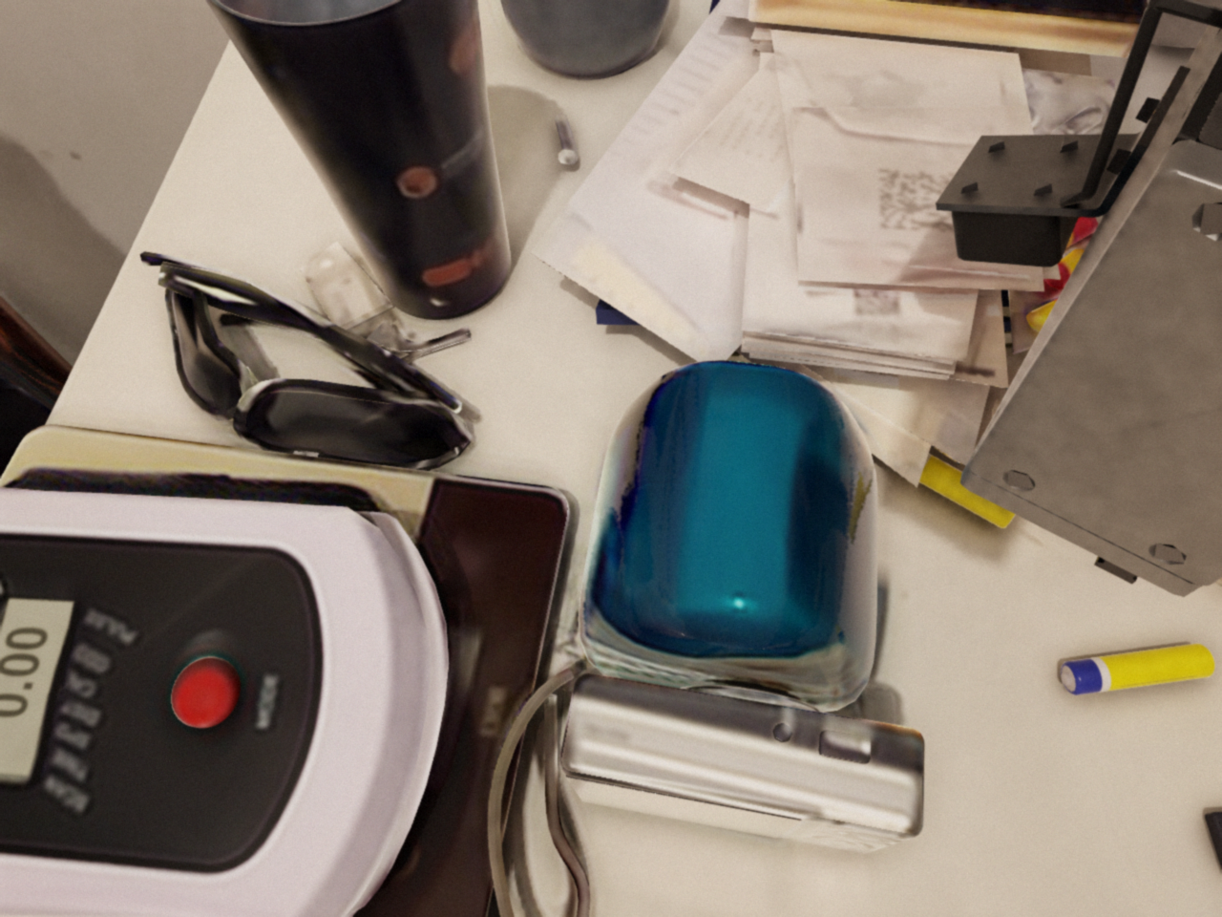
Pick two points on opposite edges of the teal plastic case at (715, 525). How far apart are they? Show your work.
Real size ≈ 8.7 cm
Edge pixels: (595, 505), (877, 552)
Size in the image = √((877 - 595)² + (552 - 505)²) = 286 px
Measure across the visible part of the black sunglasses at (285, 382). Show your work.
Real size ≈ 5.4 cm
Edge pixels: (252, 445), (321, 317)
Size in the image = √((321 - 252)² + (445 - 317)²) = 145 px
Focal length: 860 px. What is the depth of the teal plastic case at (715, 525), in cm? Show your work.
Depth = focal length · real size / size in the image = 860 · 8.7 / 286 = 26.2 cm
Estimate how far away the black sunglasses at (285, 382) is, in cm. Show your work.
Depth = focal length · real size / size in the image = 860 · 5.4 / 145 = 32.0 cm
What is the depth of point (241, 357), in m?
0.347
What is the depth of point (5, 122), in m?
0.633
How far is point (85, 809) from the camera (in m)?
0.217
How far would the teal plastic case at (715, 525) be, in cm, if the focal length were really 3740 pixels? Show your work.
Depth = focal length · real size / size in the image = 3740 · 8.7 / 286 = 113.8 cm
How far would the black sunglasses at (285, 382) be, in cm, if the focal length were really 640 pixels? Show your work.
Depth = focal length · real size / size in the image = 640 · 5.4 / 145 = 23.8 cm
